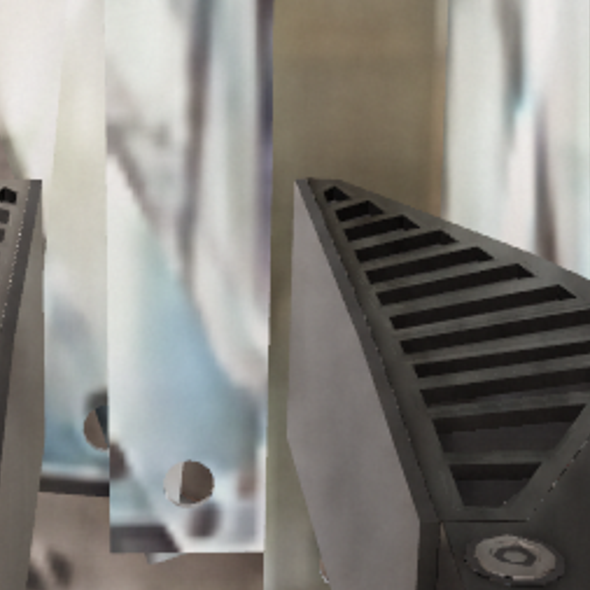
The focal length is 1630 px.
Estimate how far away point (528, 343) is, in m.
0.119
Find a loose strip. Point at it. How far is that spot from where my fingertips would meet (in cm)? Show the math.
Where the fingertips would meet: pixel (167, 314), depth ≈ 15.9 cm
Loose strip: pixel (199, 208), depth ≈ 18.3 cm
Forward = object depth - fingertip depth = 18.3 - 15.9 = 2.4 cm
Right of the fingertips ≈ 0.4 cm
Down from the fingertips ≈ -0.9 cm
Distance = √(forward² + right² + down²) = √(2.4² + 0.4² + (-0.9)²) = 2.6 cm
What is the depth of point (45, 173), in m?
0.186
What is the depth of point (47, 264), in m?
0.186
